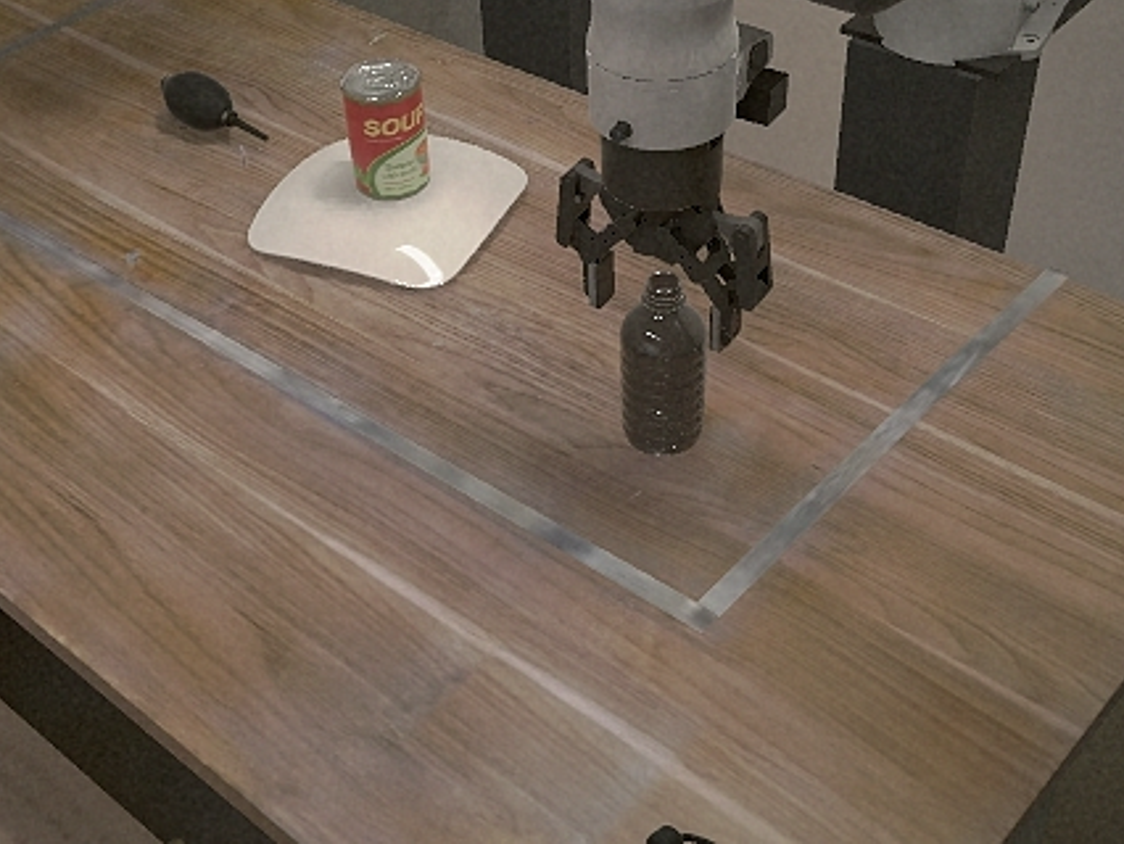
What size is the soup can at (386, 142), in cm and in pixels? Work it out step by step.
Physical size ≈ 11.9 cm
Edge pixels: (378, 58), (392, 199)
Apparent size = √((392 - 378)² + (199 - 58)²) = 142 px
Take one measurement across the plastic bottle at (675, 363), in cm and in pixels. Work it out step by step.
Physical size ≈ 5.7 cm
Edge pixels: (620, 363), (706, 363)
Apparent size = 706 - 620 = 86 px
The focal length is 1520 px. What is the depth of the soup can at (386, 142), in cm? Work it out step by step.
Distance from the camera = focal length × physical size / apparent size = 1520 × 11.9 / 142 = 127.4 cm
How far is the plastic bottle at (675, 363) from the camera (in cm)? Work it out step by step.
Distance from the camera = focal length × physical size / apparent size = 1520 × 5.7 / 86 = 100.7 cm
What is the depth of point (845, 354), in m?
1.143
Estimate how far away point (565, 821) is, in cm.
85.3
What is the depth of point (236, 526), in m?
1.052
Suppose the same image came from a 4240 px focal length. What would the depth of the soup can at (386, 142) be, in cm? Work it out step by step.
Distance from the camera = focal length × physical size / apparent size = 4240 × 11.9 / 142 = 355.3 cm
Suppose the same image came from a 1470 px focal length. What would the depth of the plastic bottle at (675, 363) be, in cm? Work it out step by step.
Distance from the camera = focal length × physical size / apparent size = 1470 × 5.7 / 86 = 97.4 cm
